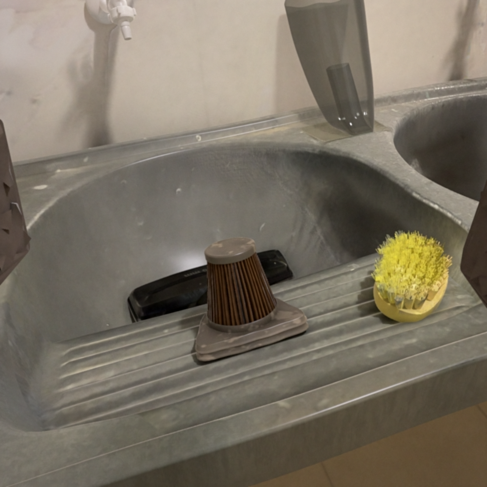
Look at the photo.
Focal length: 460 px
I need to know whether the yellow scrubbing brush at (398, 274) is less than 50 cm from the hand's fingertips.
Yes

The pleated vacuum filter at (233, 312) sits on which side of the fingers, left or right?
Left

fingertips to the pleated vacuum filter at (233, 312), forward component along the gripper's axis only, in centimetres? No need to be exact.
26 cm

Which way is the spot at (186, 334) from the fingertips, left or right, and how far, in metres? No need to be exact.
Left: 0.07 m

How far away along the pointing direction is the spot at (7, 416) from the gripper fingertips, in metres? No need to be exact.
0.16 m

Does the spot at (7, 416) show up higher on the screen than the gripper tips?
No

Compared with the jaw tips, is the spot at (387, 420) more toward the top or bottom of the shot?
Bottom

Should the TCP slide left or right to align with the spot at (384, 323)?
Right

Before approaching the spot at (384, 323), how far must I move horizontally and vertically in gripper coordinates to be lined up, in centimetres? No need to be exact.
Right: 12 cm and down: 25 cm

